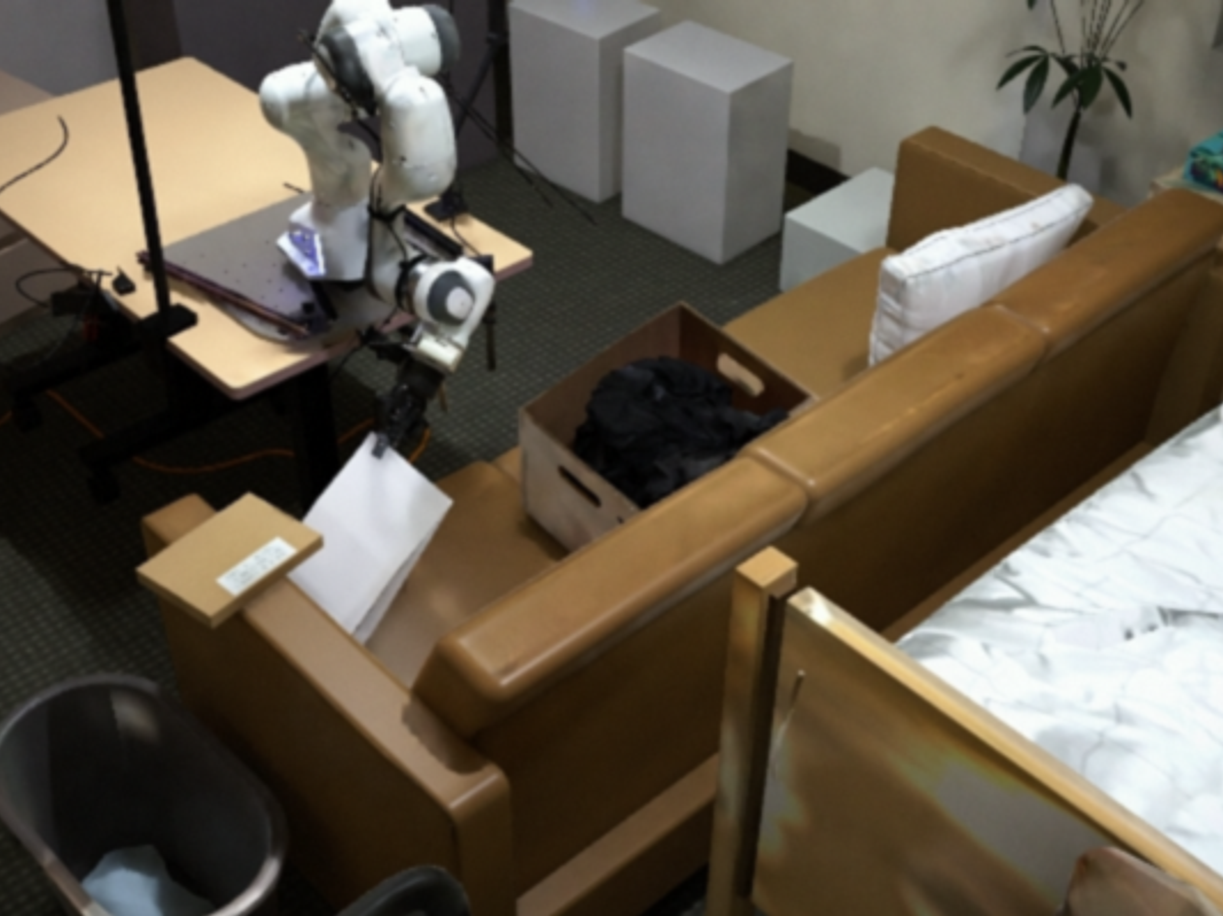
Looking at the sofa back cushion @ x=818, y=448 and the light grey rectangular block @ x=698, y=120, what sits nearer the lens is the sofa back cushion.
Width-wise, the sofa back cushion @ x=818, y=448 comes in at 0.15 m.
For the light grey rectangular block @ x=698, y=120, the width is 0.46 m.
